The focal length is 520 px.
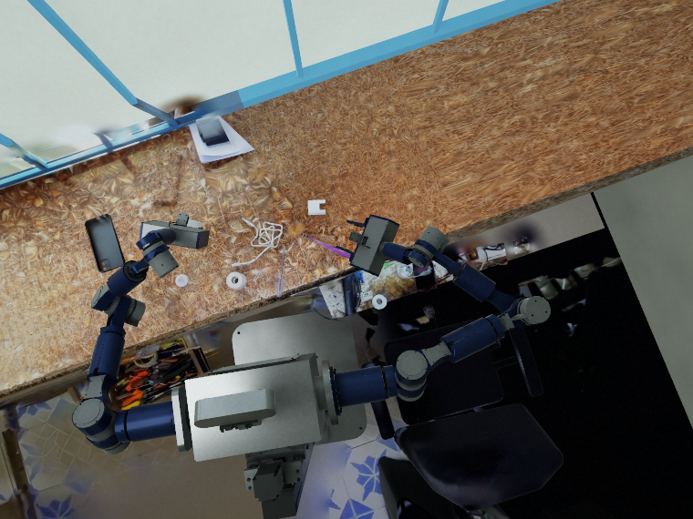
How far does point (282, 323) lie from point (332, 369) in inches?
40.82

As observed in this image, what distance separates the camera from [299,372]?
1158 mm

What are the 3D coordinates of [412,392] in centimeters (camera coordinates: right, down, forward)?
(15.4, 31.2, 121.1)

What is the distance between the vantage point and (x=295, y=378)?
115.7 centimetres

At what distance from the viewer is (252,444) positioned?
1.140 m

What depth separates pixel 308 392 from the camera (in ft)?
3.783

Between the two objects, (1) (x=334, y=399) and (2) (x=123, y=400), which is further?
(2) (x=123, y=400)

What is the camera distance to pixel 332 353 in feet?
7.265

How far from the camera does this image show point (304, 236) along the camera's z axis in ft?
5.189

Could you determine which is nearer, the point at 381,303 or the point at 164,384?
the point at 381,303

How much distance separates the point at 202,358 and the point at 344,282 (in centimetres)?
74.6

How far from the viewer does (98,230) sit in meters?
1.586

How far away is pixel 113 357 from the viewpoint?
4.125 ft

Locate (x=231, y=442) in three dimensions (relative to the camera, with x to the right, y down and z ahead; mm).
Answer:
(-253, 402, 1140)

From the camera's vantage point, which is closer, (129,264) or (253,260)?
(129,264)

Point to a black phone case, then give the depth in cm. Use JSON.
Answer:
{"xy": [103, 228], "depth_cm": 158.7}

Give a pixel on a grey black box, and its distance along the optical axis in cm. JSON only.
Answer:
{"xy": [211, 137], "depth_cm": 160.0}

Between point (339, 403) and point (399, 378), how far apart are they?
0.154 m

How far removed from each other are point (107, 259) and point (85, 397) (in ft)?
1.694
